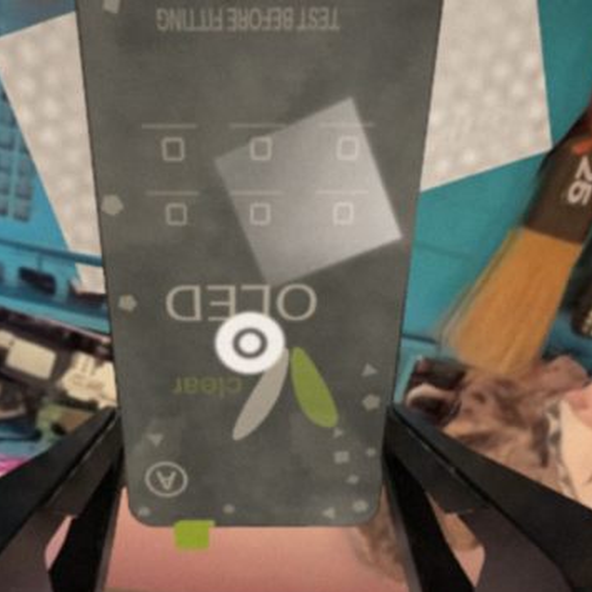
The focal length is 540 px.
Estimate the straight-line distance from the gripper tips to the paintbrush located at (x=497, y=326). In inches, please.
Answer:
4.8
